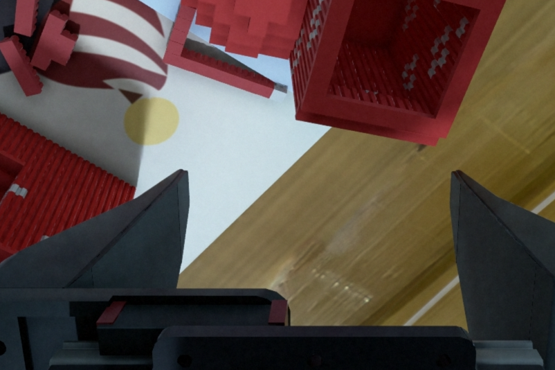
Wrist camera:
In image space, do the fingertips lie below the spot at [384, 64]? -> yes
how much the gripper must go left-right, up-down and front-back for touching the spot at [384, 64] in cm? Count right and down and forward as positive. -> (2.8, -3.6, 9.4)
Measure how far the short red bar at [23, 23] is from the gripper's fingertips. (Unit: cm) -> 17.4
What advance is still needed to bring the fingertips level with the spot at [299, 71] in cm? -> 5.4
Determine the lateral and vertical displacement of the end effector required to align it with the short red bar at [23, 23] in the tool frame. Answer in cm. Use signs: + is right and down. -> (-13.4, -5.4)
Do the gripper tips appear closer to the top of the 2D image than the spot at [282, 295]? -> yes
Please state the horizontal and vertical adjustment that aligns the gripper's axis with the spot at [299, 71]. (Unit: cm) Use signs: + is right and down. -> (-0.8, -3.8)
